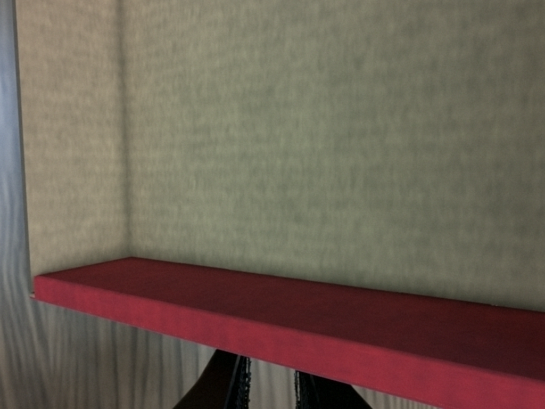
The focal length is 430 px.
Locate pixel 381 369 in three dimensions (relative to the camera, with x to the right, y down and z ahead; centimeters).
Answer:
(2.0, 3.1, 8.0)

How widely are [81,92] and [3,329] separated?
4.17 inches

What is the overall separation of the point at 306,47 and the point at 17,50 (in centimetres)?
9.4

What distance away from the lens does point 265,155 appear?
5.49 inches

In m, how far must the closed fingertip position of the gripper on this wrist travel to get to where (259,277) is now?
0.018

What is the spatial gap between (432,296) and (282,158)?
0.059m

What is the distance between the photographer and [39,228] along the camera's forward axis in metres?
0.149

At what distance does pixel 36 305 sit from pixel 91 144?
0.256 ft

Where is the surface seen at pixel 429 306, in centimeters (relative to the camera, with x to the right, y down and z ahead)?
(3.8, 2.5, 10.5)

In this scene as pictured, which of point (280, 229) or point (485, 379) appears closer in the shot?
point (485, 379)

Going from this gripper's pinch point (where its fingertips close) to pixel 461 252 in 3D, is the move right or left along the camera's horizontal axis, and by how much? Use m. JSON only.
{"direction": "right", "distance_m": 0.047}

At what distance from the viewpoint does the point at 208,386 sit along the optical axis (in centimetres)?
9.4

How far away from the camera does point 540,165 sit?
3.88 inches

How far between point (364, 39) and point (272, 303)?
7.5cm

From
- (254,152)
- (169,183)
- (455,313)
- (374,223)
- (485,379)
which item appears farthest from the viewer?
(169,183)

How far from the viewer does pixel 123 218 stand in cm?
17.7

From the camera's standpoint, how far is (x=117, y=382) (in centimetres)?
20.4

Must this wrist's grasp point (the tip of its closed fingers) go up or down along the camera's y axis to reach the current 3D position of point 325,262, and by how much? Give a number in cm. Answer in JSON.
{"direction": "up", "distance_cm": 2.2}

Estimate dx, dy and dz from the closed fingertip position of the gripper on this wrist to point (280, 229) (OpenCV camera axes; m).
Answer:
(0.003, -0.031, 0.006)

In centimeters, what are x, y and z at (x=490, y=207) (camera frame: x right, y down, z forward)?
(5.3, 0.1, 10.5)

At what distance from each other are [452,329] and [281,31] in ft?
0.317

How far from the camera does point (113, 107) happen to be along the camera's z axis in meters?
0.172

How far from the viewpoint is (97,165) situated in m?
0.167

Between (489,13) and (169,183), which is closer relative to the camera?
(489,13)

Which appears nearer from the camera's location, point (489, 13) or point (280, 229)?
point (489, 13)

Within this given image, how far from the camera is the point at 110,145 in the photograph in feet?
0.562

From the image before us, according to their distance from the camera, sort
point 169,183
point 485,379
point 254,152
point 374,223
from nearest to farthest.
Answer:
1. point 485,379
2. point 374,223
3. point 254,152
4. point 169,183
